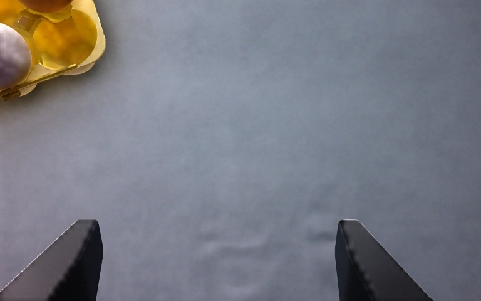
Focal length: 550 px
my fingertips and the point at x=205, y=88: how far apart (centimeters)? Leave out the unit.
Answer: 25.3
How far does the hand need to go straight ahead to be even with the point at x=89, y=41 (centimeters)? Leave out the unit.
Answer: 27.0
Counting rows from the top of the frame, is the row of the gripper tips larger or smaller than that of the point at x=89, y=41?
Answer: larger
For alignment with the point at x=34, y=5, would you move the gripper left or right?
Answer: left
